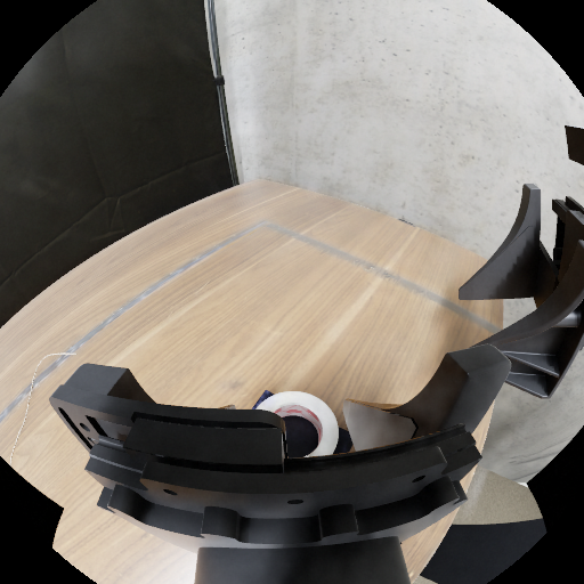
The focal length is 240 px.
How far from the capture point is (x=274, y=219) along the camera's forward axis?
49.3 centimetres

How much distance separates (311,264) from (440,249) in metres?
0.28

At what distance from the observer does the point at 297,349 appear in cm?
26.2

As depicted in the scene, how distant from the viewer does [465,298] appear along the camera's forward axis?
7.22 inches

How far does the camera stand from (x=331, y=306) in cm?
31.0

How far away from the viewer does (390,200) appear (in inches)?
19.64

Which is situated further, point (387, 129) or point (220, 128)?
point (220, 128)

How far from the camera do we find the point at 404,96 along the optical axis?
337 mm

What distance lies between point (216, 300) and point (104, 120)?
0.48 meters

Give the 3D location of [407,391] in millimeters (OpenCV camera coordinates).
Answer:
(121, 105, 219)

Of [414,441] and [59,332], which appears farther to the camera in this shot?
[59,332]

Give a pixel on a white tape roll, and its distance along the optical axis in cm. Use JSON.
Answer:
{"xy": [283, 406], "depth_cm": 17.0}

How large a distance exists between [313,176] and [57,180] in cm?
62.5

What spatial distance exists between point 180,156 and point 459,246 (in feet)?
2.34

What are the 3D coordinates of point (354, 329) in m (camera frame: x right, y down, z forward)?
(0.075, 0.045, 0.283)

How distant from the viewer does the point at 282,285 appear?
0.34 metres

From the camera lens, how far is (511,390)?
47.5 cm

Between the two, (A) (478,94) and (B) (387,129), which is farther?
(B) (387,129)
